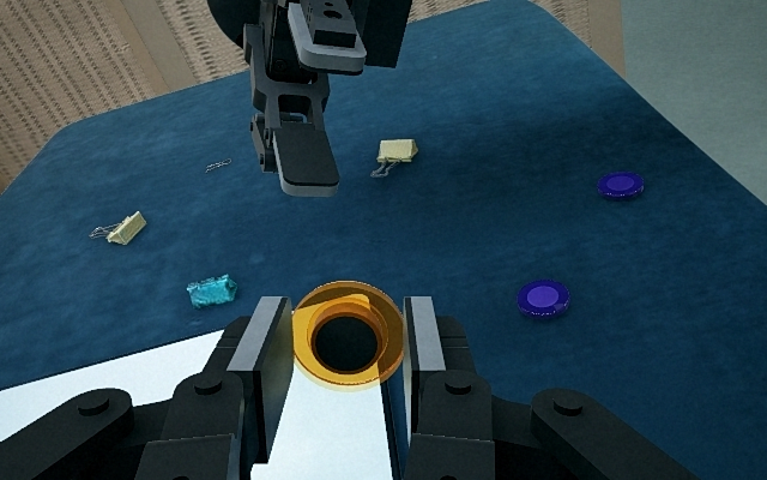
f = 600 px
Checking the yellow binder clip at (398, 153) against the teal binder clip at (210, 297), the one nearer my gripper is the teal binder clip.
The Euclidean distance from the gripper fingertips to the purple disc at (538, 304) is 8.8 inches.
